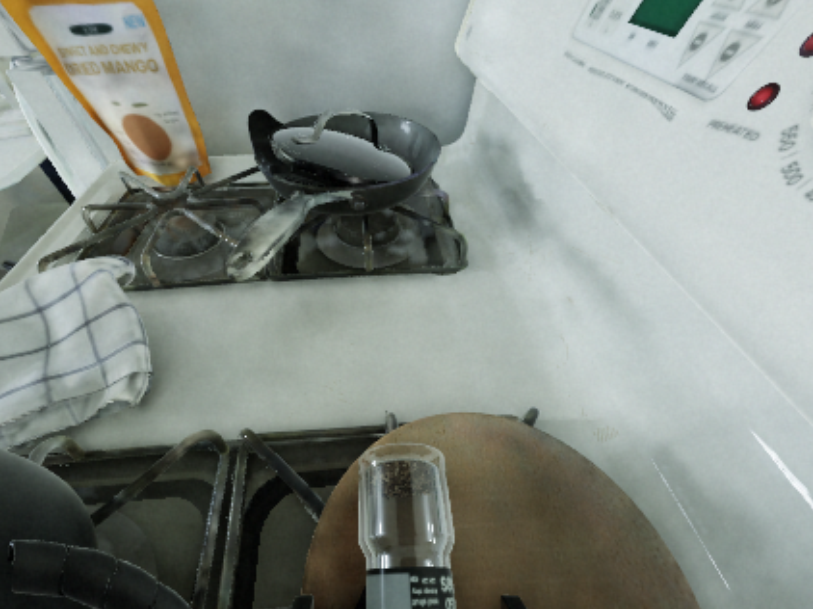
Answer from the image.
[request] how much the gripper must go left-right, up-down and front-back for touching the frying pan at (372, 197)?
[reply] Left 1.4 cm, up 25.4 cm, forward 17.4 cm.
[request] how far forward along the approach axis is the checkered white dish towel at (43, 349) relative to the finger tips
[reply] Roughly 13.3 cm.
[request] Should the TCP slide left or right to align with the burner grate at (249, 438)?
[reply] Left.
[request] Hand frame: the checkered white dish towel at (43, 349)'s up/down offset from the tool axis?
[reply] Up 10.6 cm.
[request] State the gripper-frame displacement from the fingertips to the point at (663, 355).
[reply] Right 17.2 cm, up 10.1 cm, forward 7.1 cm.
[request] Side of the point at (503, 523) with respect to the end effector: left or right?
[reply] Right.
